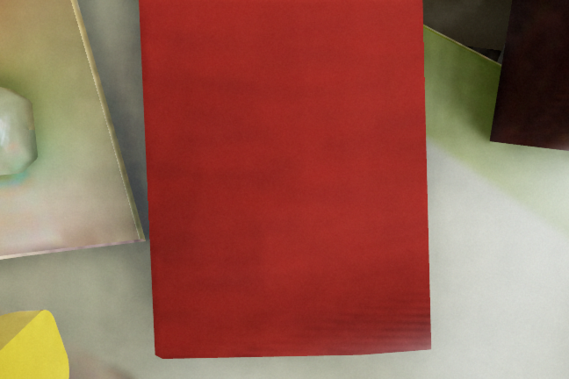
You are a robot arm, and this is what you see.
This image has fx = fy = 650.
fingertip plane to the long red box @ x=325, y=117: 1.4 inches
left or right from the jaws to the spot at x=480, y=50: right
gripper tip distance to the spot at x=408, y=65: 2.0 inches
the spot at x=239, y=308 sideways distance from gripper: left 0.6 inches
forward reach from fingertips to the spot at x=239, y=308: 0.7 inches
